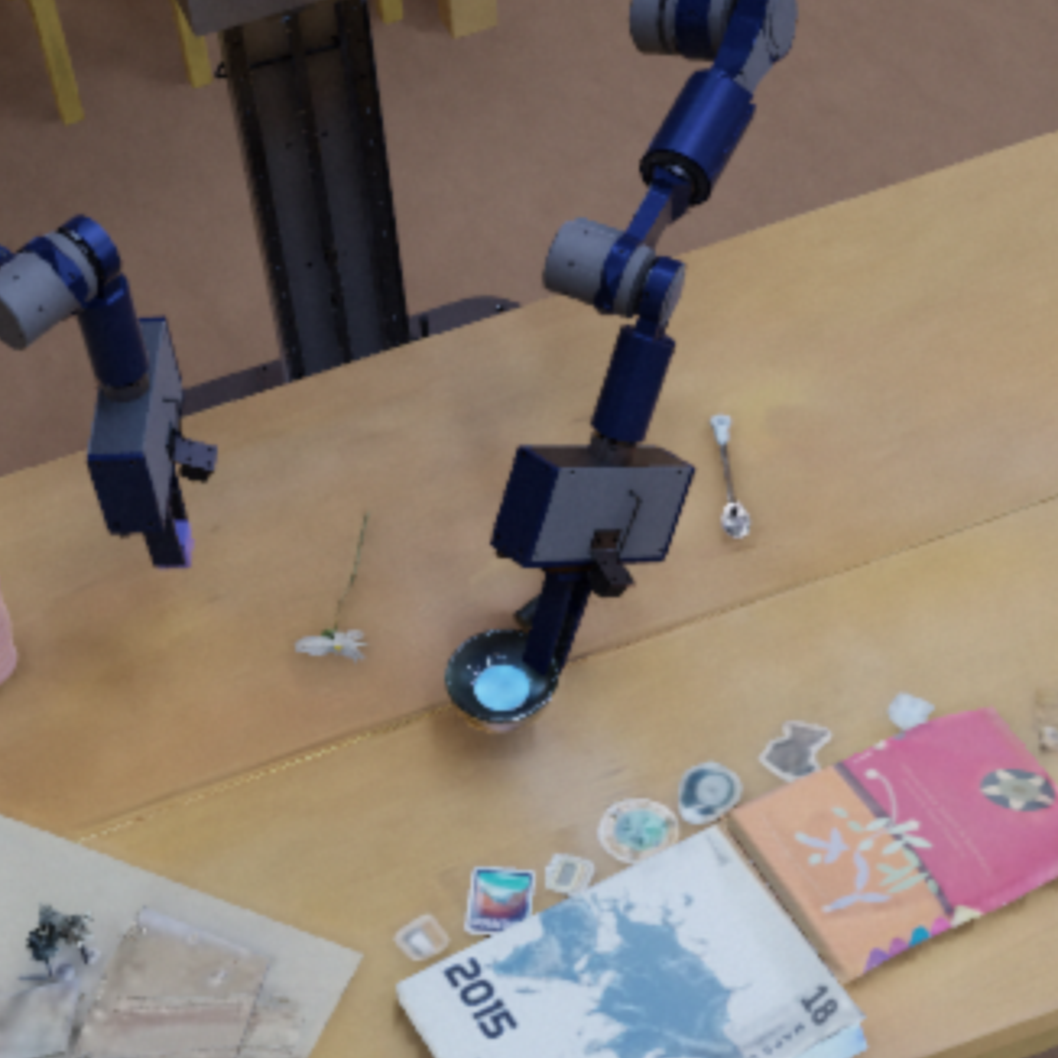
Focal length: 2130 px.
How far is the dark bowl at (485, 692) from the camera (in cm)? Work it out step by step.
True span ≈ 9.1 cm
Edges: (444, 681), (558, 681)
Apparent span = 558 − 444 = 114 px
Depth = focal length × true span ÷ apparent span = 2130 × 9.1 ÷ 114 = 170.0 cm
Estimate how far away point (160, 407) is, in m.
1.641
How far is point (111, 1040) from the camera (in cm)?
161.5
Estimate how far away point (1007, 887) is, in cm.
159.8
